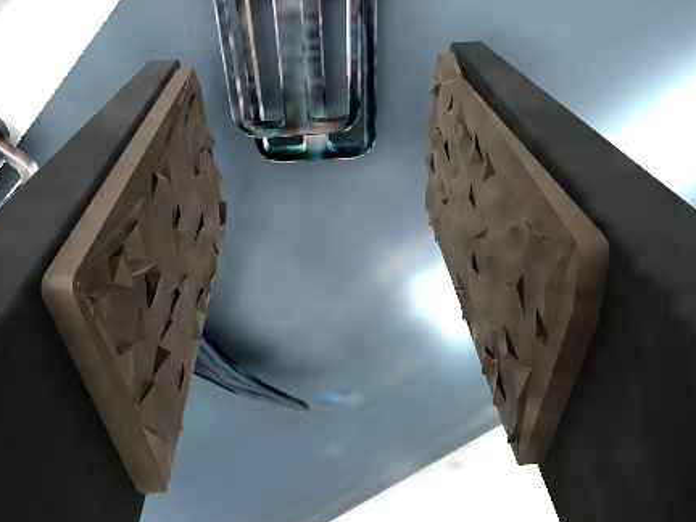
Say the depth of the surface at 190,84. Round it. Don't use digits.

Seven centimetres.

Can you measure the surface at 294,42 to the surface at 134,345? Round it. Don't use digits.

Five centimetres.

How much more depth does the surface at 294,42 have than the surface at 609,295? Round it. Don't use digits.

Four centimetres.

How far is the surface at 303,4 located from the surface at 190,84? Round it. Don't use digits.

Two centimetres.

The surface at 134,345 or the surface at 303,4, which one's closer?

The surface at 134,345.

From this vantage point, how far off is the surface at 469,306? Round it. Don't use digits.

Six centimetres.

